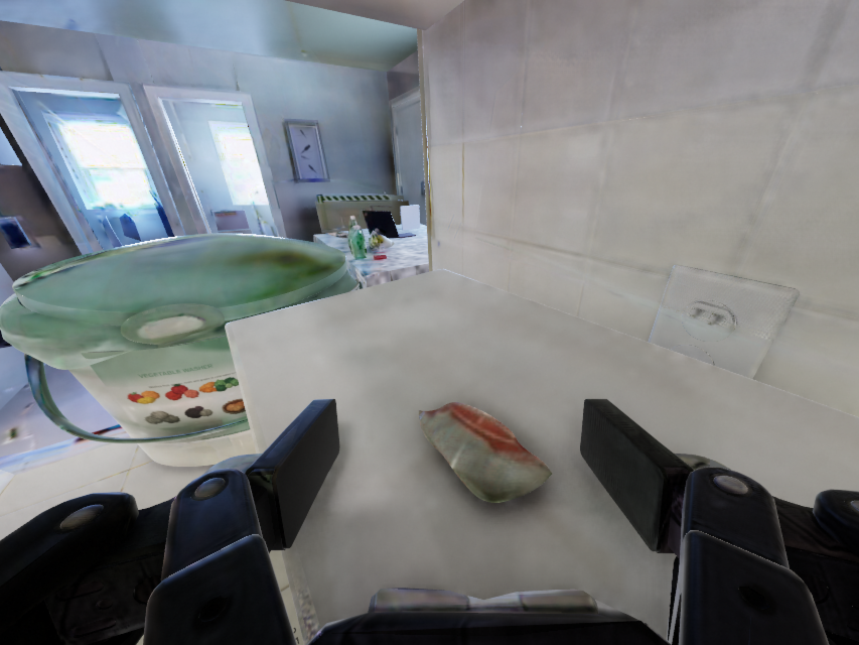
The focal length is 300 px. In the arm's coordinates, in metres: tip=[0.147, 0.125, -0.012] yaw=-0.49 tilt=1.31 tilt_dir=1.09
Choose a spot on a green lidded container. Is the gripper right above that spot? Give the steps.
Green lidded container: pixel (35, 340)
Going straight down, the gripper lands at: (459, 430)
Offset right in the image ≈ -0.362 m
Offset up in the image ≈ 0.135 m
Image right, in the arm's axes = (cos(yaw), sin(yaw)) = (cos(-0.49), sin(-0.49)) = (0.882, -0.471)
Image up, in the arm's axes = (-sin(yaw), cos(yaw)) = (0.471, 0.882)
Move = offset right * image right + offset up * image up = -0.362 * (0.882, -0.471) + 0.135 * (0.471, 0.882) = (-0.256, 0.290) m
New position = tip + move = (0.147, 0.125) + (-0.256, 0.290) = (-0.109, 0.415) m
Distance to move = sqrt((-0.256)^2 + 0.290^2) = 0.387 m
Lined up (within 0.02 m)? 0.387 >= 0.02, so no
